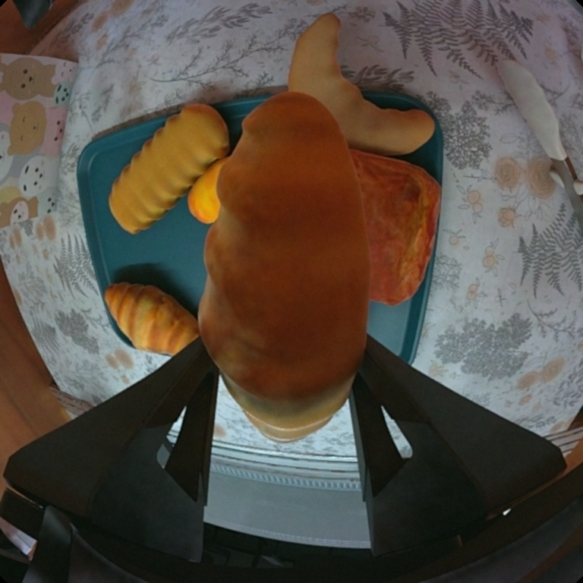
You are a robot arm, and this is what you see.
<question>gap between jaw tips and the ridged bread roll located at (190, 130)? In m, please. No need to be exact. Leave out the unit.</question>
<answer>0.17</answer>
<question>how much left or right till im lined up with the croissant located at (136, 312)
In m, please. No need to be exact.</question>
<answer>0.15 to the left</answer>
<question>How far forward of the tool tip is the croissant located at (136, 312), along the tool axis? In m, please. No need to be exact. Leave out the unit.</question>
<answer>0.14</answer>
